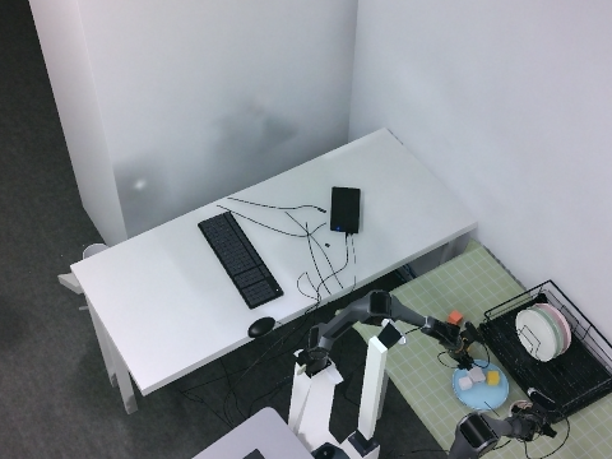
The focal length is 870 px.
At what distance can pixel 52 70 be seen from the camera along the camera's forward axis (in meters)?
3.53

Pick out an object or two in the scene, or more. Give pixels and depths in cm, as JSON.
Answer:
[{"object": "black rectangular box", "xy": [344, 200], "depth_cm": 332.5}, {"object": "white plate", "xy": [542, 329], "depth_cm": 291.4}, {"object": "keyboard", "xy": [214, 231], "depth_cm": 323.1}, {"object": "black dish rack", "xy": [573, 378], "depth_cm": 294.3}]

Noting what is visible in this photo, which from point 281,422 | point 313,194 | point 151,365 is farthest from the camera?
point 313,194

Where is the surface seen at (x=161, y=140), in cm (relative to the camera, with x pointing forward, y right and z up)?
(335.1, -56.0, 34.3)

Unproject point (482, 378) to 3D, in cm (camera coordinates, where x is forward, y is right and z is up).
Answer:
(289.6, 58.2, -49.0)

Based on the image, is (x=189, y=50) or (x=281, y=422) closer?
(x=281, y=422)

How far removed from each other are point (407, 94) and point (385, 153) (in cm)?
26.3

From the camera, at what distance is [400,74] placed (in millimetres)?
3385

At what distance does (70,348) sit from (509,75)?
86.33 inches

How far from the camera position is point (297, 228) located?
10.727 feet

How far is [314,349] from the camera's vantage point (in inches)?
107.98

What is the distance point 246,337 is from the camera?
2961mm

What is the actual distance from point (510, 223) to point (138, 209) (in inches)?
58.04

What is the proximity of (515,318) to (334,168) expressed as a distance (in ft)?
3.01

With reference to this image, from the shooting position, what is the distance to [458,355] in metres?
2.77

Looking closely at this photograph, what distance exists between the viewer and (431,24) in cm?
307.0

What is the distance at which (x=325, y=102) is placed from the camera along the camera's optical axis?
3.75 m

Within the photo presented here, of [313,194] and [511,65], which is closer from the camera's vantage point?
[511,65]
